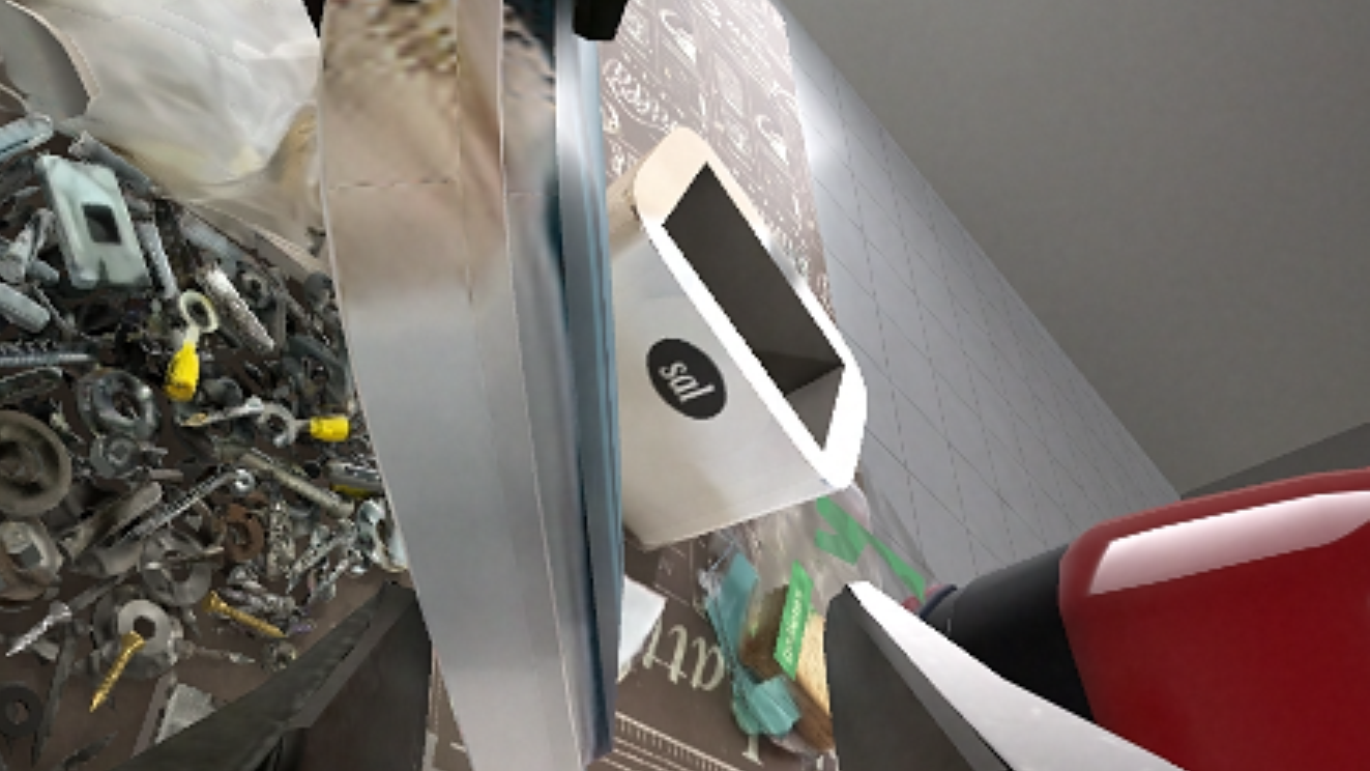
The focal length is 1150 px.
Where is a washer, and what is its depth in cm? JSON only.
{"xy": [100, 390], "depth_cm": 29.7}
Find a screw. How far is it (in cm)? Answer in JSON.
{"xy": [73, 626], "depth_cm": 27.7}
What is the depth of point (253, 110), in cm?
31.1
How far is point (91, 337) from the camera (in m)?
0.31
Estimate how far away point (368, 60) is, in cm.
10.2
